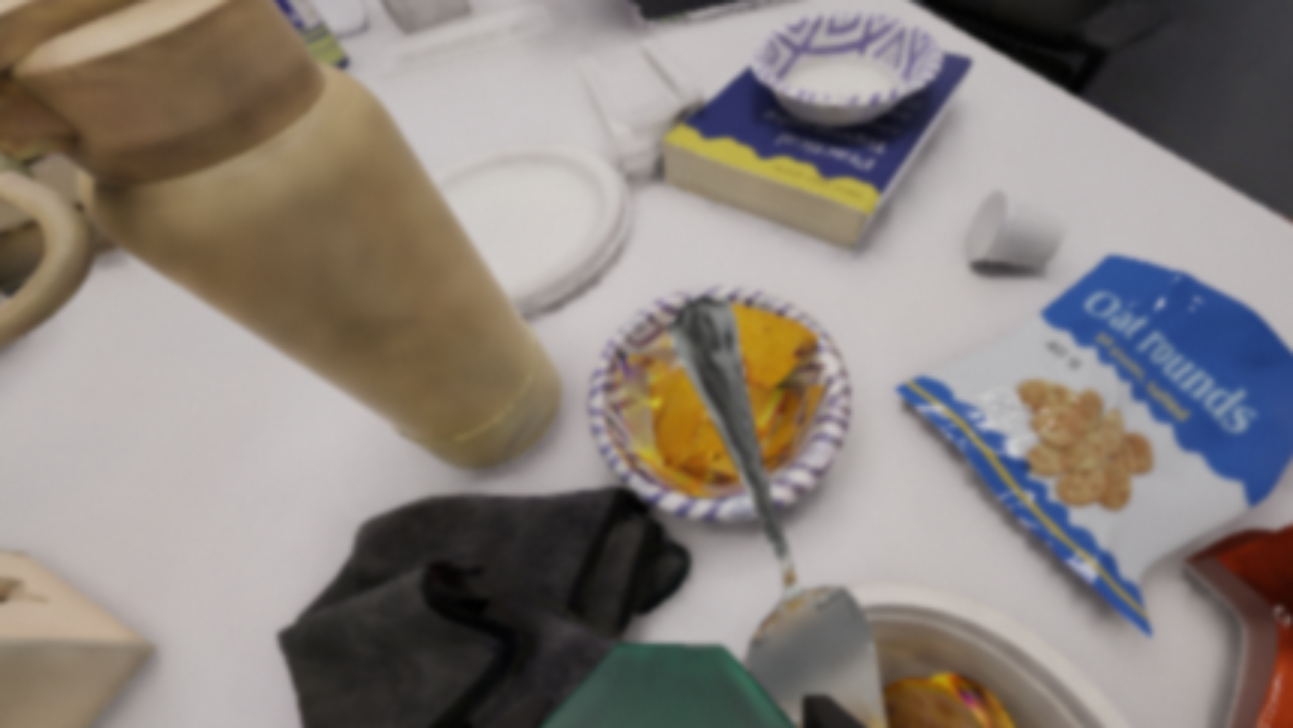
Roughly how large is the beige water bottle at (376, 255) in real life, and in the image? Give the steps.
True size ≈ 19.3 cm
Edges: (190, 132), (561, 378)
Apparent size = √((561 - 190)² + (378 - 132)²) = 445 px
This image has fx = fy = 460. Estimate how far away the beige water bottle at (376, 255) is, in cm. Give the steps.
Depth = focal length · true size / apparent size = 460 · 19.3 / 445 = 20.0 cm
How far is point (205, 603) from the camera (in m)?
0.26
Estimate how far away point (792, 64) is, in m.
0.42
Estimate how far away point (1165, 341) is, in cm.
25.5
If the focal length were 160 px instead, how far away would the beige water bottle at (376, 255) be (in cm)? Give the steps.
Depth = focal length · true size / apparent size = 160 · 19.3 / 445 = 6.9 cm
